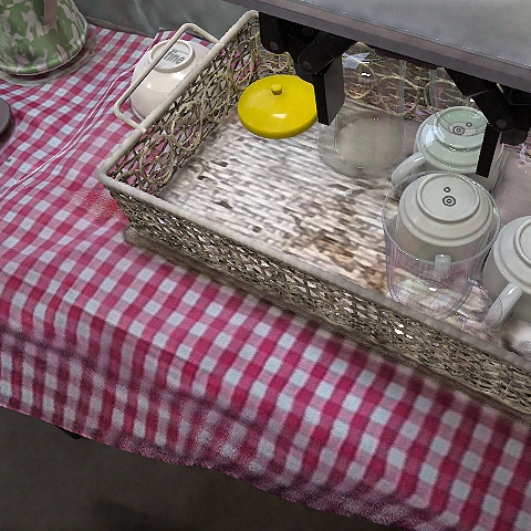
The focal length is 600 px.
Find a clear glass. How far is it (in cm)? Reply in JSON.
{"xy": [443, 217], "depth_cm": 42.6}
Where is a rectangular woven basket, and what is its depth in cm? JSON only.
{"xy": [299, 237], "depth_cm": 54.1}
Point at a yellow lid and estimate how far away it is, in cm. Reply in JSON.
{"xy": [276, 120], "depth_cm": 59.8}
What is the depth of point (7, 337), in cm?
54.5
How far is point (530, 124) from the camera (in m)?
0.269
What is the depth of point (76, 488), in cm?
116.3
